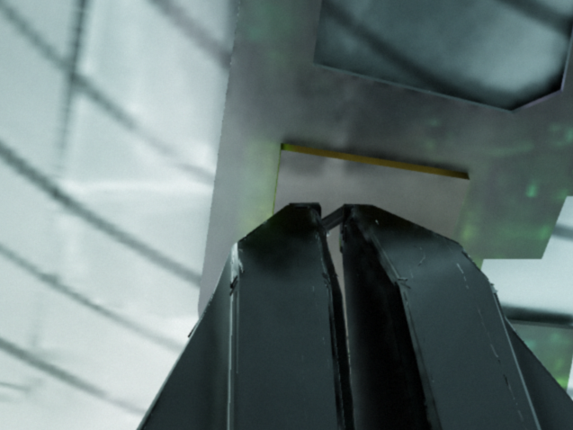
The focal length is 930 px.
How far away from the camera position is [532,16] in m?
0.102

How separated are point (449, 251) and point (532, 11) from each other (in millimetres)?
36

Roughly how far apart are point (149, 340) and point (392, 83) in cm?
5.0

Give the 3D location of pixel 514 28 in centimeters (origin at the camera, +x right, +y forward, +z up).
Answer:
(2.5, 10.3, 2.1)

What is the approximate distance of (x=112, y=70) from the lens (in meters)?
0.105

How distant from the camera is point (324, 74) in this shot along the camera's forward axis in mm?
103

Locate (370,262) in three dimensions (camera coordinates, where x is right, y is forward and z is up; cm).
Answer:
(0.7, 8.2, -0.4)

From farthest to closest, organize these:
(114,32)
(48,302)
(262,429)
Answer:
(48,302)
(114,32)
(262,429)

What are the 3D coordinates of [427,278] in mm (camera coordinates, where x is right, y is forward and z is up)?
(11, 73, -5)

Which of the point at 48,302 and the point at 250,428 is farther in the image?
the point at 48,302

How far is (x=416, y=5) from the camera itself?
3.99 inches

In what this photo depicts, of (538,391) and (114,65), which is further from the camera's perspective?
(114,65)

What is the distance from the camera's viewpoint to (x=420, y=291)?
7.1 centimetres

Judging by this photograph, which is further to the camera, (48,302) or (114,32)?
(48,302)

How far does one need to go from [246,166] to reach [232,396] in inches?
1.99

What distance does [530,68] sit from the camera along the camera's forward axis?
0.347 feet

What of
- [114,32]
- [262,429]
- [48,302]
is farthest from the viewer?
[48,302]

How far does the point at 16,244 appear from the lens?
119mm

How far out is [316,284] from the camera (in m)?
0.071

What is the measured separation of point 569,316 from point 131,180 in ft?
0.204

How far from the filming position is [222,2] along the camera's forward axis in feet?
0.330
